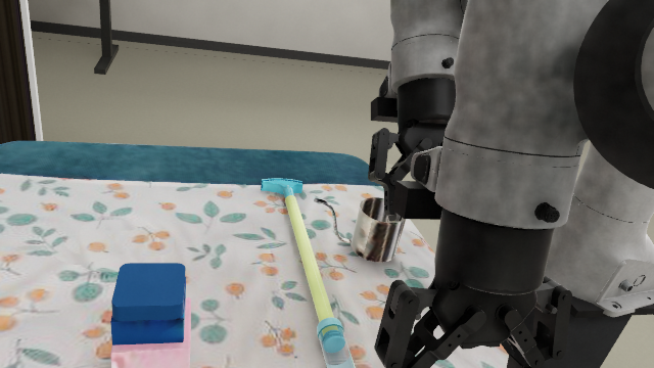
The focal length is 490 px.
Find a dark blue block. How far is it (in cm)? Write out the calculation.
Location: (140, 320)
Opposite edges: (148, 262), (148, 343)
Span in the image = 343 - 262 = 81 px
Physical span: about 7.7 cm
Distance = focal length * physical span / span in the image = 490 * 7.7 / 81 = 46.6 cm
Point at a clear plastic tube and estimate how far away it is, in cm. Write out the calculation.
Location: (337, 354)
Opposite edges: (322, 348), (346, 341)
Span in the image = sqrt((346 - 322)^2 + (348 - 341)^2) = 25 px
Physical span: about 2.9 cm
Distance = focal length * physical span / span in the image = 490 * 2.9 / 25 = 56.8 cm
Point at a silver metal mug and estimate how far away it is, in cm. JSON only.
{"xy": [384, 242], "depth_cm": 73.2}
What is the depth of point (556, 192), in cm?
29.8
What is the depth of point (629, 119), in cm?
19.3
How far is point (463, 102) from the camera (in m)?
0.32
